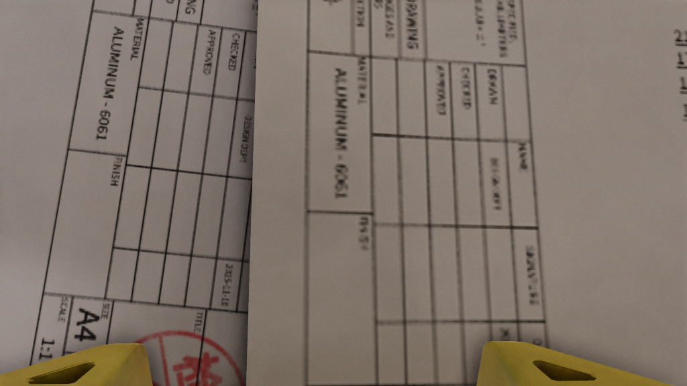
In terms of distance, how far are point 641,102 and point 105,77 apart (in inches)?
3.65

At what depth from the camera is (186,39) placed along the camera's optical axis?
0.11m

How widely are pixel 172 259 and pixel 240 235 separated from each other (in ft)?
0.04

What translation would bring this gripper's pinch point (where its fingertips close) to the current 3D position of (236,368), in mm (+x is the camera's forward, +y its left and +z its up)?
(8, 13, -3)

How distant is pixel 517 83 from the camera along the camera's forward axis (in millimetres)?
115

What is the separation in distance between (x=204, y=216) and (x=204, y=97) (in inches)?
0.80

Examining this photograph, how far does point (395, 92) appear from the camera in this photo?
11.1 centimetres

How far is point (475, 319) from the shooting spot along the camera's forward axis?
0.10m

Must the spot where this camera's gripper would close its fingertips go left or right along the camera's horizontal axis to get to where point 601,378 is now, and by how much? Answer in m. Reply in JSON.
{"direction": "right", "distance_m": 0.033}

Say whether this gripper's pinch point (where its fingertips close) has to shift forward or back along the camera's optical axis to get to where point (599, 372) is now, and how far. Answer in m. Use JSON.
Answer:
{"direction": "back", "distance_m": 0.019}

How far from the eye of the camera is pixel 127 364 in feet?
0.27

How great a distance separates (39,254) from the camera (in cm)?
10.5

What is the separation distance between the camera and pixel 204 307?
106 millimetres

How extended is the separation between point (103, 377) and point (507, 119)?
7.5 cm

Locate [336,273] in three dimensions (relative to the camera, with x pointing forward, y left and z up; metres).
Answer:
(0.102, 0.001, -0.012)

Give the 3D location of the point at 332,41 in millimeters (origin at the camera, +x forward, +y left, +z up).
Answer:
(110, 2, 25)

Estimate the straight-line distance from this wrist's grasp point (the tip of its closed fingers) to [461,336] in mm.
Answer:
23

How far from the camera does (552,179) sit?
112 millimetres

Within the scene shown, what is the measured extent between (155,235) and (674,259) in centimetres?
8.6

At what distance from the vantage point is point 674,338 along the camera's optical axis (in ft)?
0.35

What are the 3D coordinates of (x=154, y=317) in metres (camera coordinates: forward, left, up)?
(0.105, 0.030, -0.020)

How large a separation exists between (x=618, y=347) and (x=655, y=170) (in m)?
0.03
